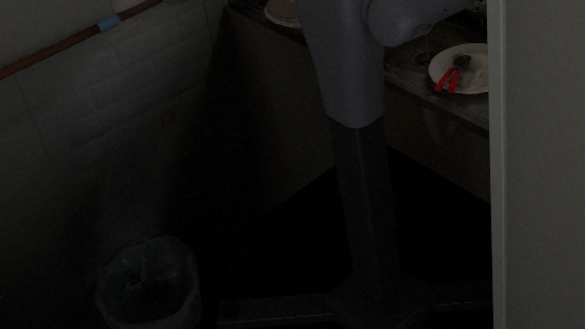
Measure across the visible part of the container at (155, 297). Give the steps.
True size: about 31.4 cm
Edges: (97, 306), (199, 282)
Size in the image = sqrt((199 - 97)^2 + (306 - 282)^2) = 105 px
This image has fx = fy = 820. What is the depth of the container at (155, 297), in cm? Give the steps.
Distance from the camera = focal length * true size / size in the image = 820 * 31.4 / 105 = 245.2 cm
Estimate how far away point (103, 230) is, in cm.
260.7
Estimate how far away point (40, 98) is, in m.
2.291
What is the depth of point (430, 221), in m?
3.012
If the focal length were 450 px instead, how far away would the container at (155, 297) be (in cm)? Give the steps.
Distance from the camera = focal length * true size / size in the image = 450 * 31.4 / 105 = 134.6 cm
